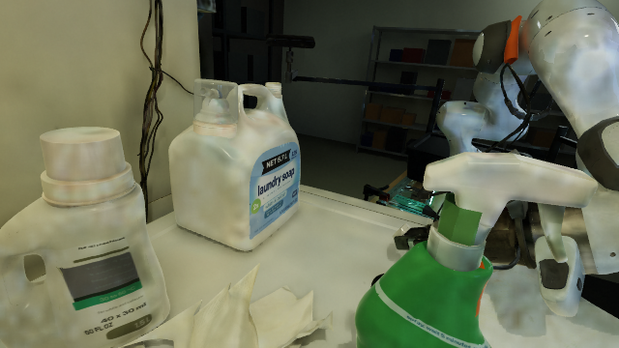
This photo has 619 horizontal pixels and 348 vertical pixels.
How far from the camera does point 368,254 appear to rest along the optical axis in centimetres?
50.0

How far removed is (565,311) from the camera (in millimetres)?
303

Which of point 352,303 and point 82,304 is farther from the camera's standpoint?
point 352,303

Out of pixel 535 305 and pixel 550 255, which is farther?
pixel 535 305

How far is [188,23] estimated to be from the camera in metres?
0.647

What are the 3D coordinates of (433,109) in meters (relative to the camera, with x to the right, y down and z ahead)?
(0.643, -0.333, 1.507)

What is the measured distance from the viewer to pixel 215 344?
0.806 ft

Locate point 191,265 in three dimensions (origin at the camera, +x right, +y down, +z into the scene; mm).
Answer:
(-179, 139, 443)

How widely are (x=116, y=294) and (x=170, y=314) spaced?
87mm

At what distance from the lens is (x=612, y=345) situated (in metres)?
0.361

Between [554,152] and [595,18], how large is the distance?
1.073 metres

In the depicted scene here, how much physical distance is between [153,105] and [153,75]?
6.6 cm

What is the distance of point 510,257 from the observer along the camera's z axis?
1.157 ft

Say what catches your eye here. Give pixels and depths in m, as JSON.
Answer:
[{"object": "clear plastic cup", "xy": [206, 109], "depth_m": 0.410}, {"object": "large white detergent jug", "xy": [236, 191], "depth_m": 0.427}, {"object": "crumpled off-white sheet", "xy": [227, 309], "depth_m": 0.257}]

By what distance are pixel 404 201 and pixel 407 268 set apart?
1.002 m

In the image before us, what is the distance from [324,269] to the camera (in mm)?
457

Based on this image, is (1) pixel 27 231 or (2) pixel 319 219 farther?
(2) pixel 319 219

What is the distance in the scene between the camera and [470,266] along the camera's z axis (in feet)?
0.554
